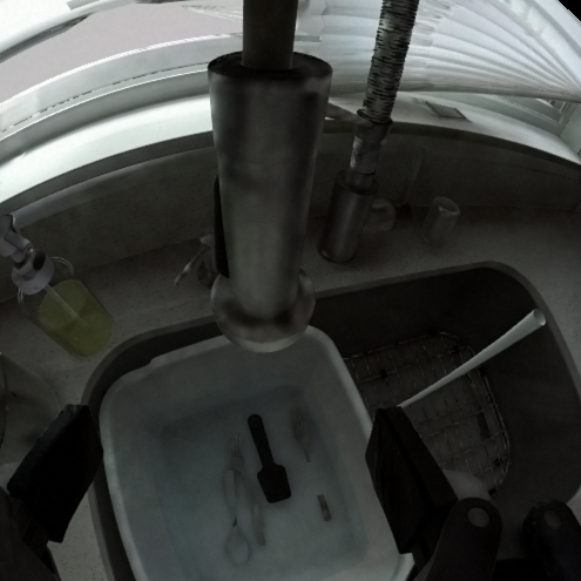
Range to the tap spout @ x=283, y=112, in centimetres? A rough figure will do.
6 cm

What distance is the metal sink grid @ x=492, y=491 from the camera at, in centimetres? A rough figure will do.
44 cm

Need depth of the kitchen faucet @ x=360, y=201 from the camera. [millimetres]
322 mm

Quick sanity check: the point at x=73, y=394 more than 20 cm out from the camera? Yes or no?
yes

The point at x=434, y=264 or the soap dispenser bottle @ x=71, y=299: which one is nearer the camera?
the soap dispenser bottle @ x=71, y=299

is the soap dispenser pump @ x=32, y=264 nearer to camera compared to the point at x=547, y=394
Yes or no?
yes

